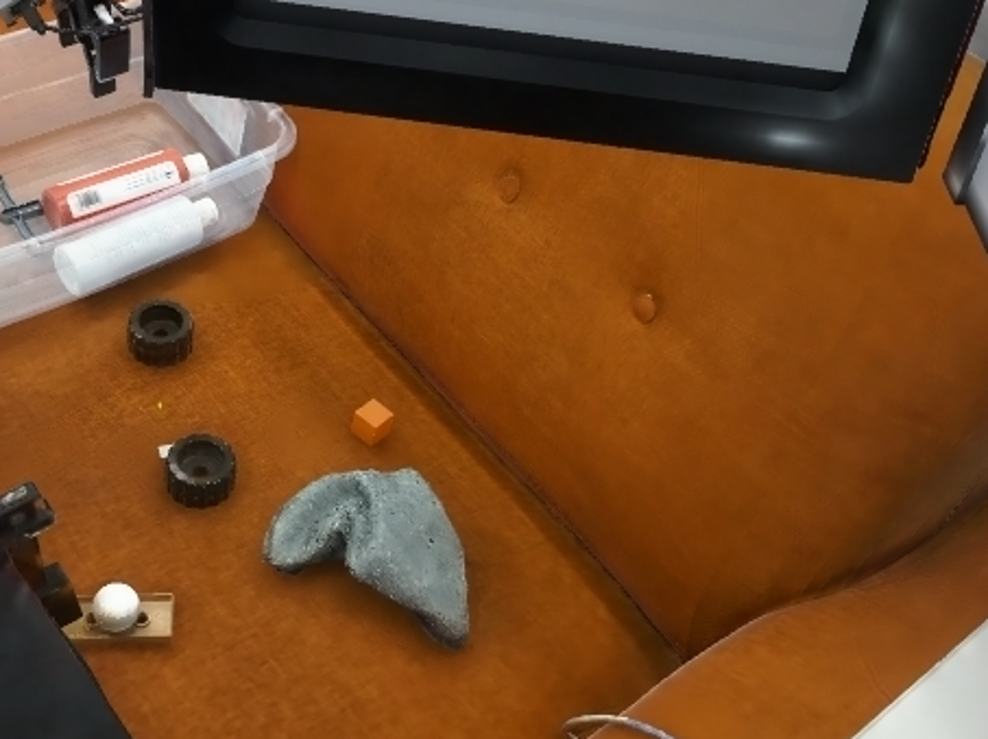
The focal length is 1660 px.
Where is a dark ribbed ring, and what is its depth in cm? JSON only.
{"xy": [171, 345], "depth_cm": 149.2}
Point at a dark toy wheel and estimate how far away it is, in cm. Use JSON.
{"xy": [203, 452], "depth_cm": 142.4}
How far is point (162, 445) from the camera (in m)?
1.446
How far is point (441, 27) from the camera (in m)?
0.768
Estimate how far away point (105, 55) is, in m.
1.393
